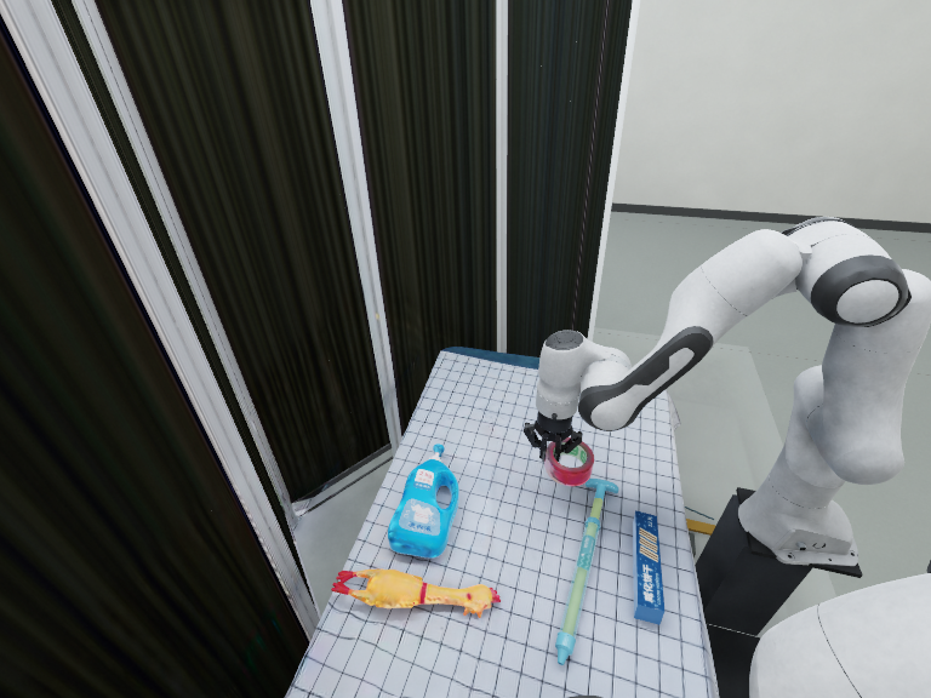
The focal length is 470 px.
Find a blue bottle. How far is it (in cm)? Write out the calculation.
Pixel: (416, 508)
Opposite edges: (411, 554), (441, 463)
Span in the image = √((441 - 411)² + (554 - 463)²) = 96 px
True span ≈ 22.3 cm
Distance from the camera = focal length · true span / span in the image = 470 · 22.3 / 96 = 109.2 cm
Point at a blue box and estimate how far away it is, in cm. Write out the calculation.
Pixel: (646, 605)
Opposite edges: (646, 514), (650, 622)
Span in the image = √((650 - 646)² + (622 - 514)²) = 108 px
True span ≈ 21.3 cm
Distance from the camera = focal length · true span / span in the image = 470 · 21.3 / 108 = 92.7 cm
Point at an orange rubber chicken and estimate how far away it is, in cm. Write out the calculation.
Pixel: (380, 581)
Opposite edges: (333, 583), (500, 600)
Span in the image = √((500 - 333)² + (600 - 583)²) = 168 px
True span ≈ 33.9 cm
Distance from the camera = focal length · true span / span in the image = 470 · 33.9 / 168 = 94.8 cm
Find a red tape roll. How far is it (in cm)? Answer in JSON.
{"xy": [559, 475], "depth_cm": 105.5}
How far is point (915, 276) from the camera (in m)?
0.687
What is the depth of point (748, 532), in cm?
104.6
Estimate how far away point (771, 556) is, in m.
1.006
